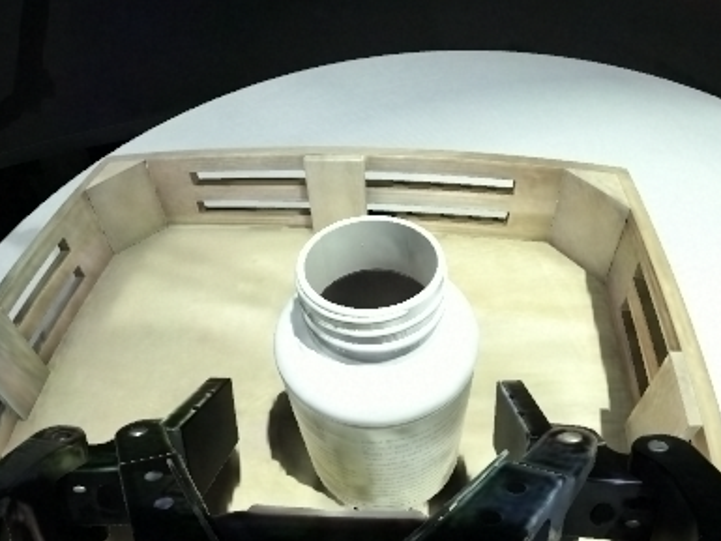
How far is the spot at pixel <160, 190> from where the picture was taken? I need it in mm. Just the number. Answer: 278
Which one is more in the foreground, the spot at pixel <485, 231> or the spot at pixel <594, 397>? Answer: spot at pixel <594, 397>
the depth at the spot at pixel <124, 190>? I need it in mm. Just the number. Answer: 265
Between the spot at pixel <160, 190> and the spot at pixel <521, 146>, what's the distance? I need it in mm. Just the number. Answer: 250
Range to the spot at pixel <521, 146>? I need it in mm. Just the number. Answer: 347
